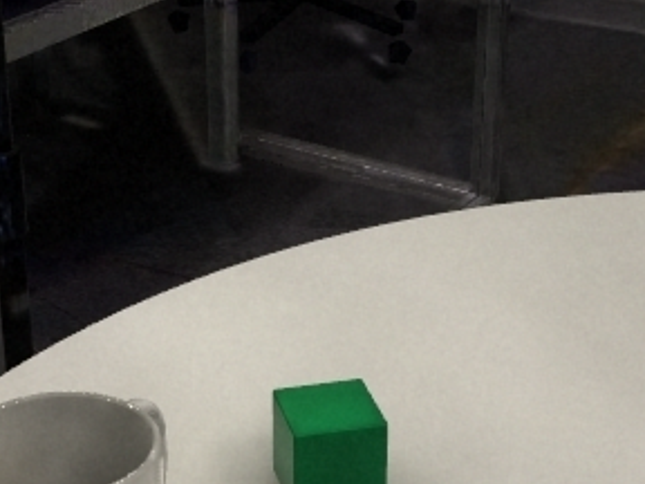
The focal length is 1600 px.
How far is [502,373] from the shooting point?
0.95 meters

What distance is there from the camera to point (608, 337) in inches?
39.11

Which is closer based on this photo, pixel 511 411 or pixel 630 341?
pixel 511 411

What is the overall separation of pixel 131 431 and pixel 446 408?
244 millimetres

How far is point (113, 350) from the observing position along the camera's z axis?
3.196 feet

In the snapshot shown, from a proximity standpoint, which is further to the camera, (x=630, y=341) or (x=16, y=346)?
(x=16, y=346)

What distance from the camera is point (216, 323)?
1.01 m

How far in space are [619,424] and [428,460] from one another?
4.56 inches

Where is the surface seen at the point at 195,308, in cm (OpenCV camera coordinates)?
(-8.2, 4.3, 102.7)

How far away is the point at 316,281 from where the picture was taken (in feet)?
3.49

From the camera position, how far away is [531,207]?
117.9 centimetres

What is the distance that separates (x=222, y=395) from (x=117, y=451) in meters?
0.19

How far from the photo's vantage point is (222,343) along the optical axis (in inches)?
38.70

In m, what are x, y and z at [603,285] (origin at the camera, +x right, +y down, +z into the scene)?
(0.186, 0.029, 1.060)

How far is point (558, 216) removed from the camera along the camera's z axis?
1164 millimetres

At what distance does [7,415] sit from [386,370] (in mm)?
291

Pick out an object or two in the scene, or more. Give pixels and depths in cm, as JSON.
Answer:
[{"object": "green cube", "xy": [332, 473], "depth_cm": 80.5}]
